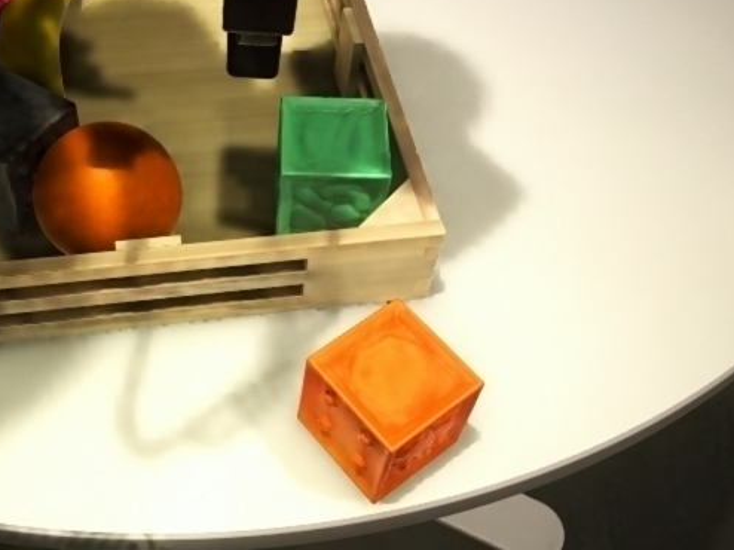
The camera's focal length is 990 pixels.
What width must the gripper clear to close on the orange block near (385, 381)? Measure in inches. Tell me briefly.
The estimated width of the orange block near (385, 381) is 2.9 inches.

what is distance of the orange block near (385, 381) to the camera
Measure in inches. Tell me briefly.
Seen from the camera, the orange block near (385, 381) lies at a depth of 16.4 inches.

